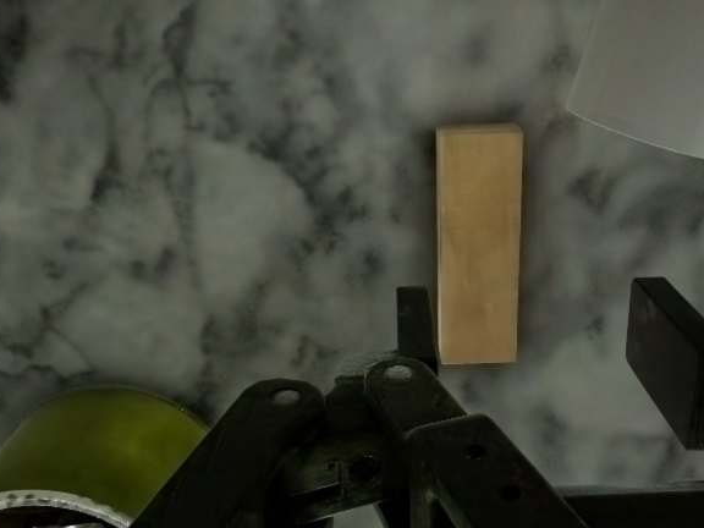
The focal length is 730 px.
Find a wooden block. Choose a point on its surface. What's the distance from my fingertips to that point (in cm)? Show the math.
Where the fingertips would meet: pixel (525, 315), depth ≈ 17.0 cm
Wooden block: pixel (477, 260), depth ≈ 22.7 cm
Ahead = object depth − fingertip depth = 22.7 − 17.0 = 5.7 cm
Right of the fingertips ≈ -0.5 cm
Down from the fingertips ≈ -1.3 cm
Distance = √(ahead² + right² + down²) = √(5.7² + (-0.5)² + (-1.3)²) = 5.9 cm
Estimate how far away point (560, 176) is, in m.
0.234
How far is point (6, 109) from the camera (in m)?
0.224
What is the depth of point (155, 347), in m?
0.252
